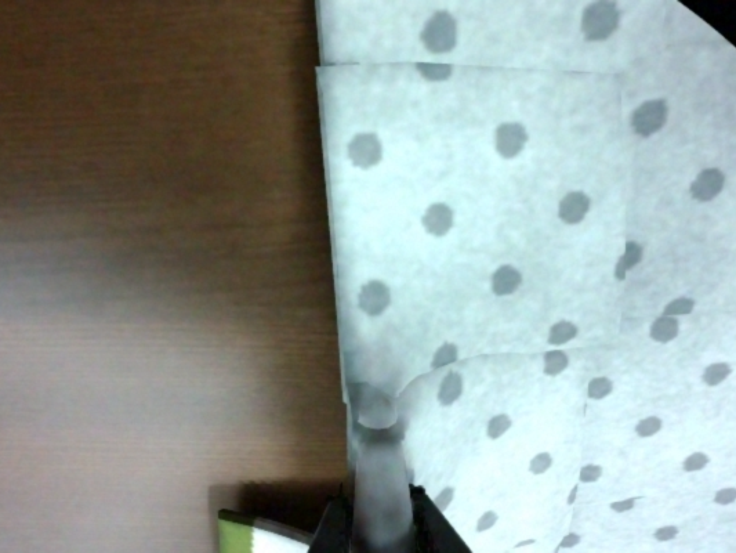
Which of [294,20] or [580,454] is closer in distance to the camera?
[294,20]

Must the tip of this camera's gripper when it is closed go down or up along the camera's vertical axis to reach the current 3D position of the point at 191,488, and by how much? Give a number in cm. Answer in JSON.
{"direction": "down", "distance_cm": 2.5}

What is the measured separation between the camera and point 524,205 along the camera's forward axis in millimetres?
98

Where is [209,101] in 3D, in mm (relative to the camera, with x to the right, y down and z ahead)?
(-42, -46, 96)

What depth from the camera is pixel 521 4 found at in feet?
0.277

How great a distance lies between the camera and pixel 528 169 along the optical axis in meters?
0.095

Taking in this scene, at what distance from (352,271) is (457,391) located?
1.70 inches

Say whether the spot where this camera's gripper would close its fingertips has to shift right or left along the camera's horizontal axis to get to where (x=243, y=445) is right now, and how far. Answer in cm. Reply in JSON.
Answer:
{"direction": "left", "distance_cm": 5.0}

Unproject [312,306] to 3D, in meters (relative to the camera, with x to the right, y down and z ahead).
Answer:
(-0.018, 0.010, 0.117)

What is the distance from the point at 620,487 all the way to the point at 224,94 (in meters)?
0.181

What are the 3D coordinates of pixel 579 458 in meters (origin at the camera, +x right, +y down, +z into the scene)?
(0.071, 0.062, 0.129)

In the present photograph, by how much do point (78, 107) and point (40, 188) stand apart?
2.7 cm

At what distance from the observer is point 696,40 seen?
0.090 metres

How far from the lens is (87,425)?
0.132 meters

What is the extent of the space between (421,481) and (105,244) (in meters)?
0.114

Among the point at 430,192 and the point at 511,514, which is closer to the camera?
the point at 430,192

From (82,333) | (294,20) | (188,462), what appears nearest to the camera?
(294,20)

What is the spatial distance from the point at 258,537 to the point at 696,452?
157 mm

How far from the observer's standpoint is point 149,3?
0.288ft

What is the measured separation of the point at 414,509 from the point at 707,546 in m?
0.147

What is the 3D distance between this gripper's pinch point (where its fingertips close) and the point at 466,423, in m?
0.033

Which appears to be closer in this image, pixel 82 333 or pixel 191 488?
pixel 82 333

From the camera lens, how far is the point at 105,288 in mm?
113

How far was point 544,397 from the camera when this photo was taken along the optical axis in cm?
11.6

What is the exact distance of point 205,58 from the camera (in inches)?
3.63

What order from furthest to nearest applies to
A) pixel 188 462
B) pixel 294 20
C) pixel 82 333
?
pixel 188 462, pixel 82 333, pixel 294 20

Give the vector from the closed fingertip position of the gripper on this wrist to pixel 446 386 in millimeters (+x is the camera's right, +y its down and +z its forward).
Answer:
(18, -30, 6)
